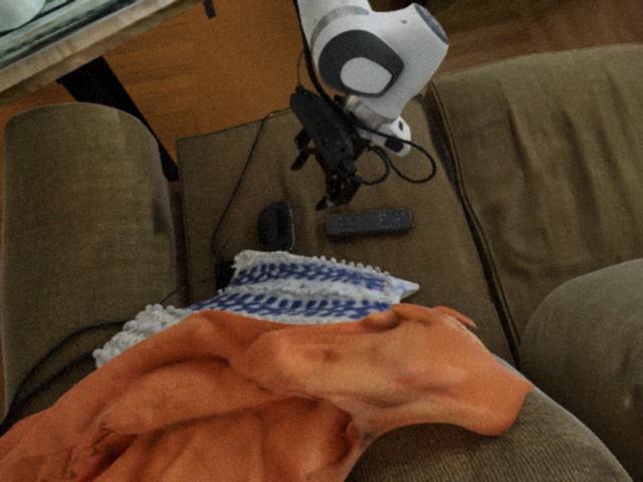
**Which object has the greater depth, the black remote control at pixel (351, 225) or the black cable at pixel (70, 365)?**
black remote control

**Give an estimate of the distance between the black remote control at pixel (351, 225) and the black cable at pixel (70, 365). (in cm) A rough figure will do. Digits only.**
54

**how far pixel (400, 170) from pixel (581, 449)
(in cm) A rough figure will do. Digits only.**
66

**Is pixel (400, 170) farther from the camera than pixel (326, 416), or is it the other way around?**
pixel (400, 170)

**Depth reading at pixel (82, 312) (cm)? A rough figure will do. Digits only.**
59

